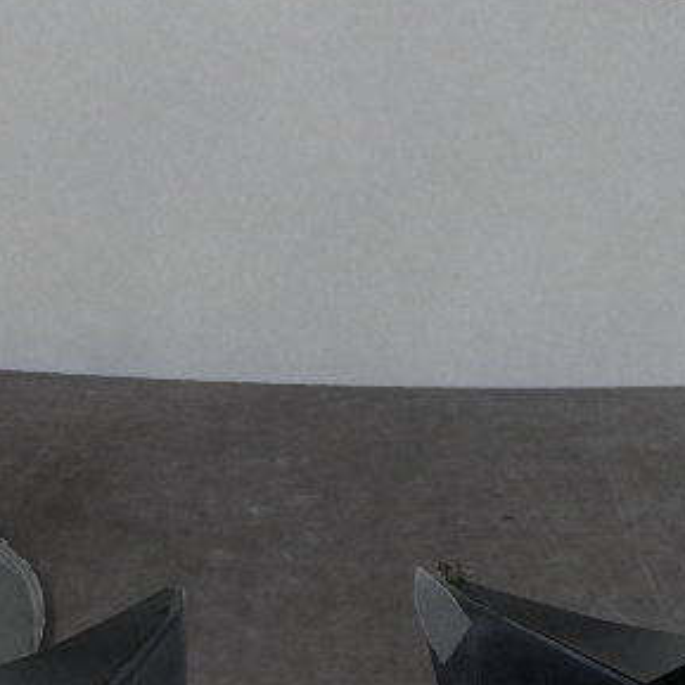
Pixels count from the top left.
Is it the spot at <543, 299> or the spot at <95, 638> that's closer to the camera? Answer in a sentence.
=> Comparing the spot at <543, 299> with the spot at <95, 638>, the nearer to the camera is the spot at <95, 638>.
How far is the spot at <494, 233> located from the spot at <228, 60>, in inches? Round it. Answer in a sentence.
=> Measured point to point, the spot at <494, 233> and the spot at <228, 60> are 13 inches apart.
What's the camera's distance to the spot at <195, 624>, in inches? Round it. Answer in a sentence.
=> Seen from the camera, the spot at <195, 624> lies at a depth of 14 inches.
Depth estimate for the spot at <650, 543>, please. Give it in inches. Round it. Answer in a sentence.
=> The spot at <650, 543> appears at a camera distance of 18 inches.
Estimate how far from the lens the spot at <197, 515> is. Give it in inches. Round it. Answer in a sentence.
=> The spot at <197, 515> appears at a camera distance of 19 inches.
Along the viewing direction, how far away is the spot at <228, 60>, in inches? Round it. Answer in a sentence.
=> The depth of the spot at <228, 60> is 26 inches.
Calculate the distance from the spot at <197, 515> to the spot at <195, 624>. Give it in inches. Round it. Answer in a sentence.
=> The distance separating the spot at <197, 515> and the spot at <195, 624> is roughly 5 inches.
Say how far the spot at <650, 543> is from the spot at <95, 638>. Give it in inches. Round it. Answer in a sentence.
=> The distance separating the spot at <650, 543> and the spot at <95, 638> is roughly 19 inches.
